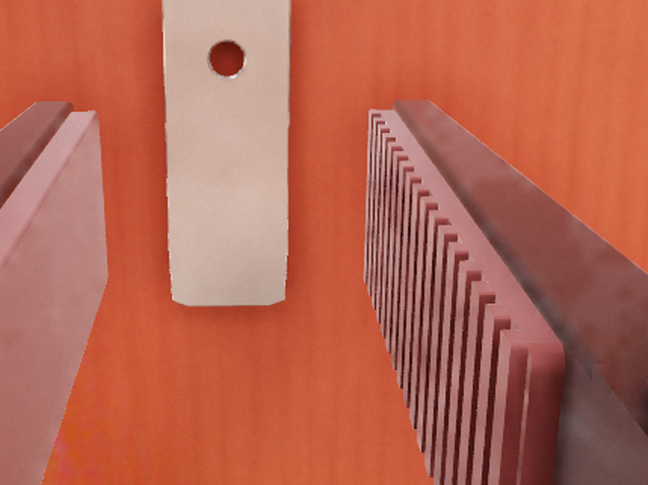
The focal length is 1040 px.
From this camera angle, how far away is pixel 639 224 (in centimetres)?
16.5

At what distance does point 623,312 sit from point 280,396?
11.2 cm

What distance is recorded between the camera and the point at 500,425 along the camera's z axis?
62mm

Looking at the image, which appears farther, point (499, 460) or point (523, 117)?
point (523, 117)

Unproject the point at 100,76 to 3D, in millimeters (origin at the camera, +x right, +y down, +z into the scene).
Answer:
(-32, -24, 151)

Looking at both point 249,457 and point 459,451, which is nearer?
point 459,451

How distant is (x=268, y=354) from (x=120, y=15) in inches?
2.25

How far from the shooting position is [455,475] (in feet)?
0.252

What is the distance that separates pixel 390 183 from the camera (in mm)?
108

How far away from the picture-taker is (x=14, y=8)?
0.483 ft

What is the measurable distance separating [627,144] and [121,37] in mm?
77

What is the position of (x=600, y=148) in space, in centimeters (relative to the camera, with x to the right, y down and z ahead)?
(4.2, -1.4, 16.1)

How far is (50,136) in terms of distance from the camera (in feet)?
0.353

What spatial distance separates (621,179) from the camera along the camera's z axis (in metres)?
0.162

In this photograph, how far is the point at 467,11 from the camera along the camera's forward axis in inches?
6.01

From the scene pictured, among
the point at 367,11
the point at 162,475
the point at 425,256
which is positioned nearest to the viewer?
the point at 425,256

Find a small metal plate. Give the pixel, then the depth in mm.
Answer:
(236, 244), 158 mm

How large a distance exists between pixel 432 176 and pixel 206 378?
0.082 meters
